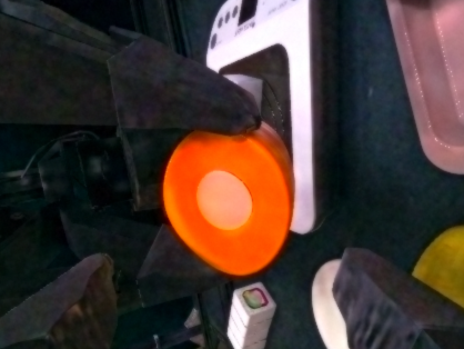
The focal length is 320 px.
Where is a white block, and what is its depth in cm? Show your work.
Position in the image: (253, 305)
Endpoints: (246, 286), (263, 321)
Size in pixels = √((263 − 246)² + (321 − 286)²) = 39 px
Actual size ≈ 4.2 cm
Distance from the camera = focal length × actual size / size in pixels = 320 × 4.2 / 39 = 34.5 cm
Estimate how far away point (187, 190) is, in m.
0.080
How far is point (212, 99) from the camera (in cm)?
6.2
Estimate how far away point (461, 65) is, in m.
0.144
